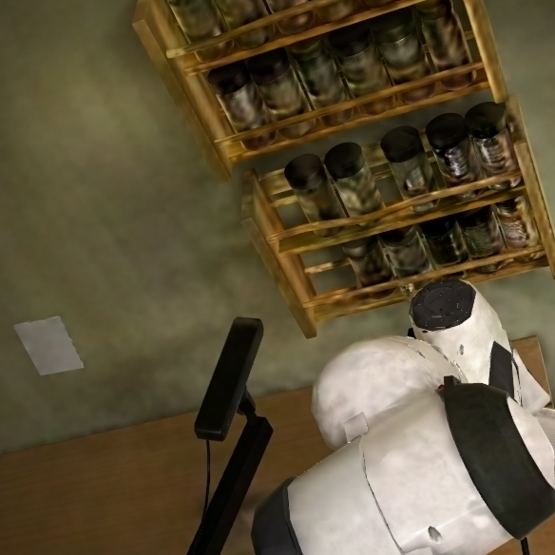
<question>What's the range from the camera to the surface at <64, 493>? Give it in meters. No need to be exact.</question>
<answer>approx. 1.7 m</answer>
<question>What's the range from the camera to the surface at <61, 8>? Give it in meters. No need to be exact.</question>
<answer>approx. 1.3 m</answer>
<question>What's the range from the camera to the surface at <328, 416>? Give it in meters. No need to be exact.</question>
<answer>approx. 0.8 m</answer>
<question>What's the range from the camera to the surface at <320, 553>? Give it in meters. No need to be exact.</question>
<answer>approx. 0.7 m</answer>
